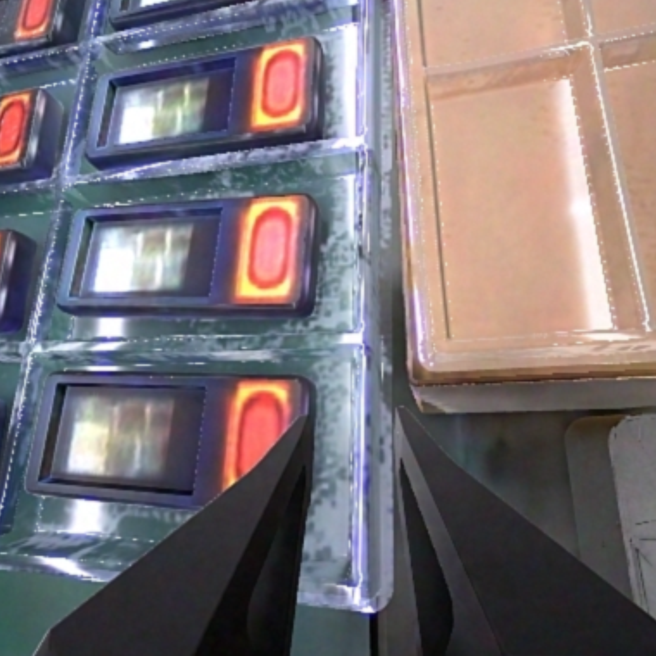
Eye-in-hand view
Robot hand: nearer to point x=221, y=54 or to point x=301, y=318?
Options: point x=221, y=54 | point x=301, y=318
point x=301, y=318
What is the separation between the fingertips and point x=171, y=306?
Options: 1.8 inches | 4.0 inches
4.0 inches
